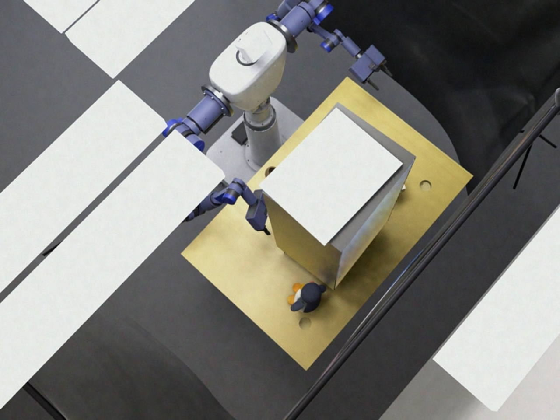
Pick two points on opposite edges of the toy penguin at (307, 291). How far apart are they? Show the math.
Real size: about 14.1 cm
Edge pixels: (299, 311), (312, 281)
Size in pixels = sqrt((312 - 299)^2 + (311 - 281)^2) = 33 px
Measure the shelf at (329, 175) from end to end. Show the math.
Real size: about 36.6 cm
Edge pixels: (291, 216), (368, 135)
Size in pixels = sqrt((368 - 291)^2 + (216 - 135)^2) = 112 px
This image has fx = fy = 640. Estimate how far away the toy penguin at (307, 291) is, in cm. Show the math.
Depth = focal length * real size / size in pixels = 640 * 14.1 / 33 = 273.5 cm
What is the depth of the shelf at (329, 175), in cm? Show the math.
Depth = focal length * real size / size in pixels = 640 * 36.6 / 112 = 209.1 cm
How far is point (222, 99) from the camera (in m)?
2.49
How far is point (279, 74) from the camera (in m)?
2.65
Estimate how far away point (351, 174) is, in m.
2.03
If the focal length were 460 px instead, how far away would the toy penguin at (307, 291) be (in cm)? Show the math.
Depth = focal length * real size / size in pixels = 460 * 14.1 / 33 = 196.5 cm
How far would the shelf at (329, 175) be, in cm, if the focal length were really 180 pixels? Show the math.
Depth = focal length * real size / size in pixels = 180 * 36.6 / 112 = 58.8 cm
